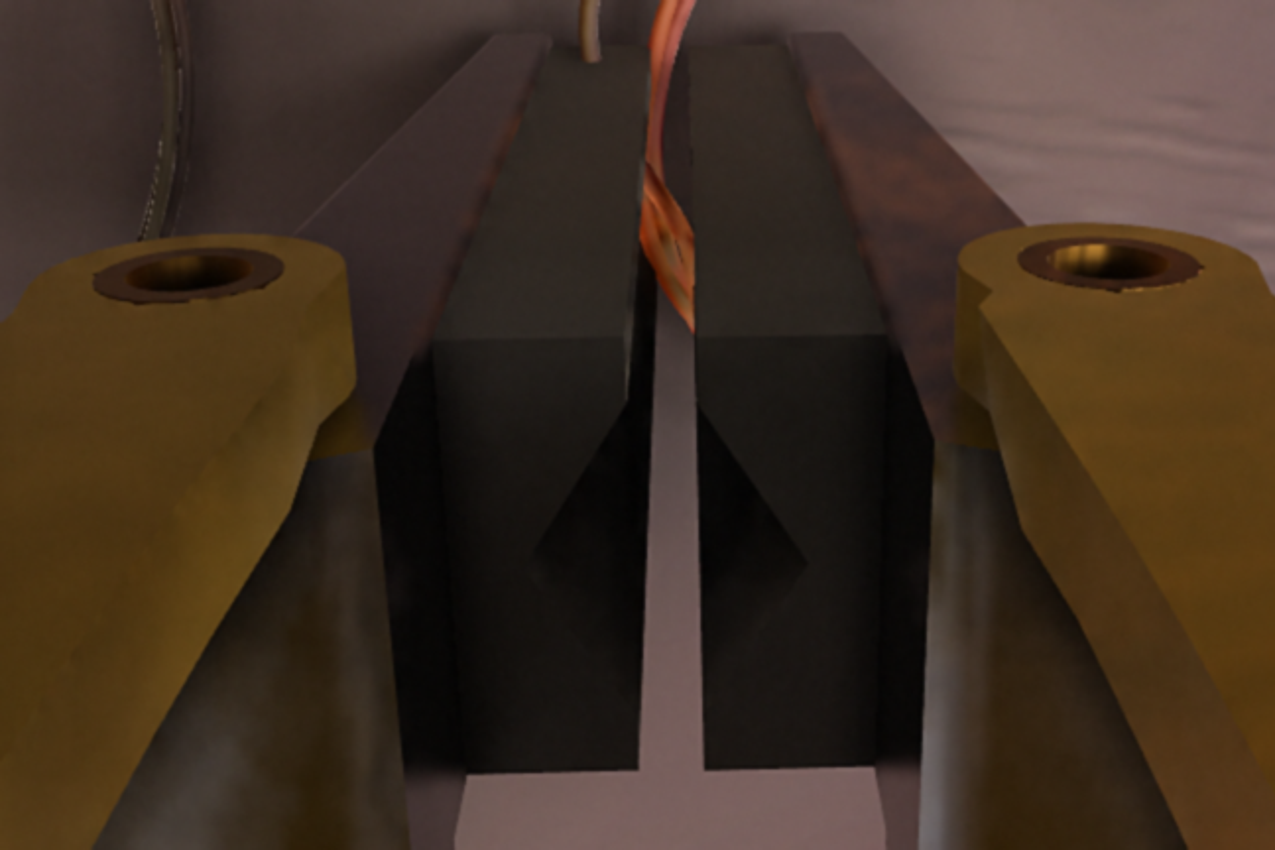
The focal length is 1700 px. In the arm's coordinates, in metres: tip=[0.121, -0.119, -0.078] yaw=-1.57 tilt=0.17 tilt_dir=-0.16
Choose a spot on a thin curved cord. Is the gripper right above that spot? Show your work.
Thin curved cord: at (162, 203)
Where the gripper would land: (669, 168)
Error right in the image ≈ -0.042 m
Error up in the image ≈ -0.002 m
Image right, in the arm's axes = (cos(yaw), sin(yaw)) = (cos(-1.57), sin(-1.57)) = (0.001, -1.000)
Image up, in the arm's axes = (-sin(yaw), cos(yaw)) = (1.000, 0.001)
Move = error right · image right + error up · image up = -0.042 · (0.001, -1.000) + (-0.002) · (1.000, 0.001) = (-0.002, 0.042) m
Target = tip + move = (0.121, -0.119) + (-0.002, 0.042) = (0.119, -0.077) m
Distance to move = √((-0.002)² + 0.042²) = 0.042 m
Lined up (within 0.02 m)? 0.042 ≥ 0.02, so no
